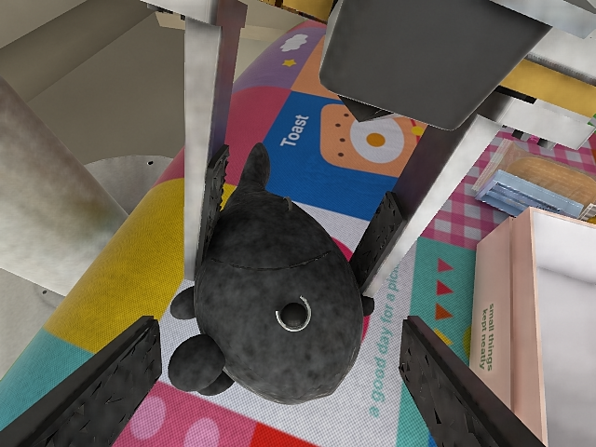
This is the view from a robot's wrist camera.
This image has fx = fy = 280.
**Taking the dark grey plush toy @ (x=276, y=331) as the closer one, how much farther is pixel (x=285, y=152), in cm?**
About 24.7 cm.

**Pixel (x=12, y=379) and pixel (x=339, y=351): which one is nearer to the camera?**
Pixel (x=339, y=351).

**I'm wondering how far the dark grey plush toy @ (x=276, y=331) is from the pale blue small box @ (x=500, y=191). Measure in cm.**
About 29.4 cm.

**between pixel (x=199, y=106) and pixel (x=299, y=34) which is further from camera**
Pixel (x=299, y=34).

**Which is closer to the camera if you compare the pale blue small box @ (x=500, y=191) and pixel (x=246, y=29)?**
The pale blue small box @ (x=500, y=191).

**What is the distance between the camera and pixel (x=388, y=338), in cm?**
About 22.2 cm.

**How far off is pixel (x=12, y=379) from pixel (x=388, y=338), in cm?**
About 31.6 cm.

